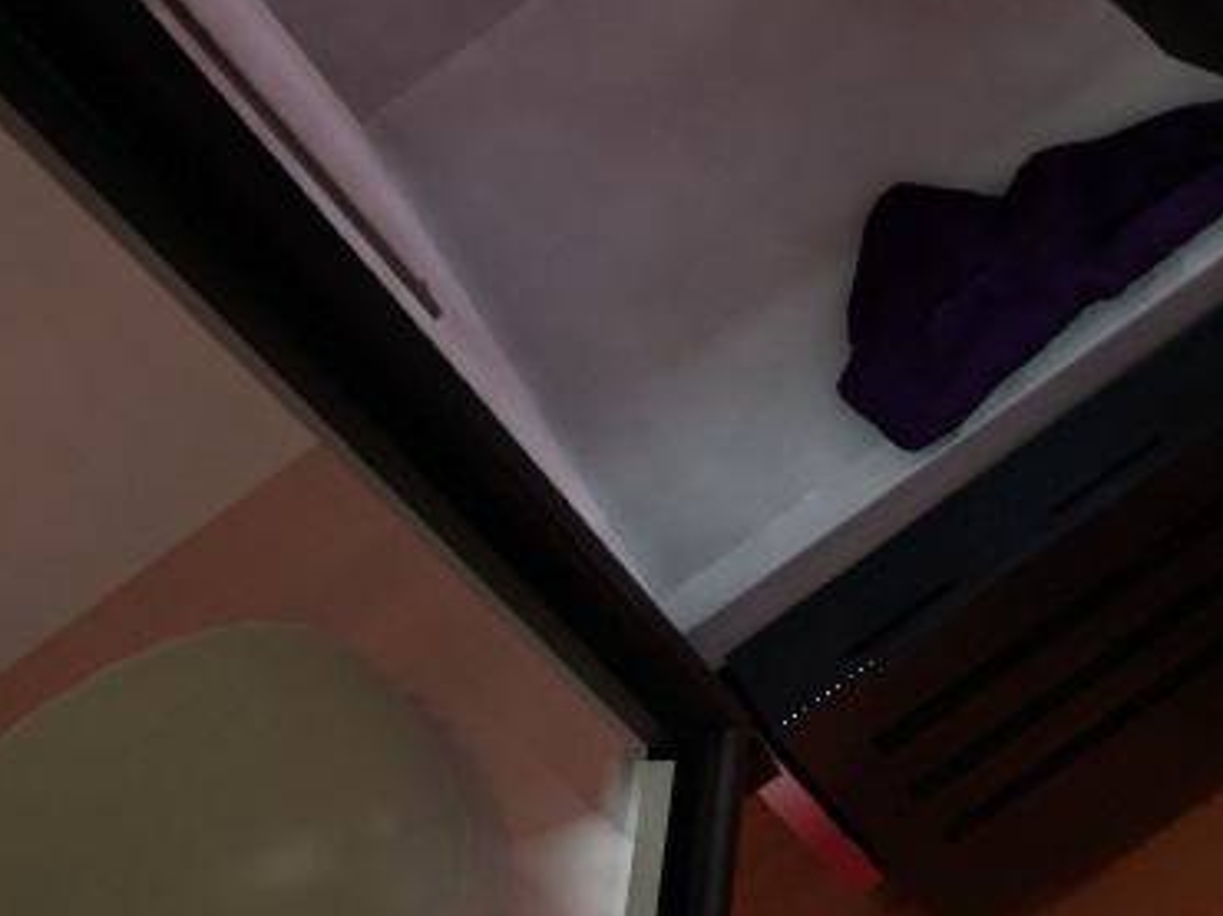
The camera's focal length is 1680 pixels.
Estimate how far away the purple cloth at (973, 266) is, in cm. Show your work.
Real size ≈ 19.4 cm
Edges: (839, 374), (1172, 109)
Apparent size = sqrt((1172 - 839)^2 + (374 - 109)^2) = 426 px
Distance from the camera = focal length * real size / apparent size = 1680 * 19.4 / 426 = 76.5 cm
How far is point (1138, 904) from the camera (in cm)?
93.2
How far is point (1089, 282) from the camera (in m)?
0.717
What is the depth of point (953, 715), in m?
0.774
